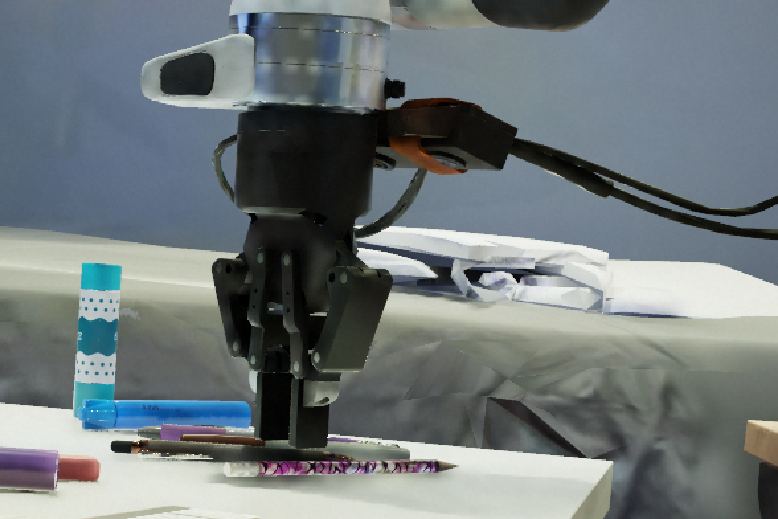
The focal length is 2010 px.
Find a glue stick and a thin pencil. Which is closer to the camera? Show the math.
Glue stick: at (102, 340), depth ≈ 133.0 cm
Thin pencil: at (383, 465), depth ≈ 114.4 cm
Comparison: 114.4 < 133.0
Closer to the camera: thin pencil
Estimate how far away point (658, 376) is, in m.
2.49
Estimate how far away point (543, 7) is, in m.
1.05
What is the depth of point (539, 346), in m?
2.55
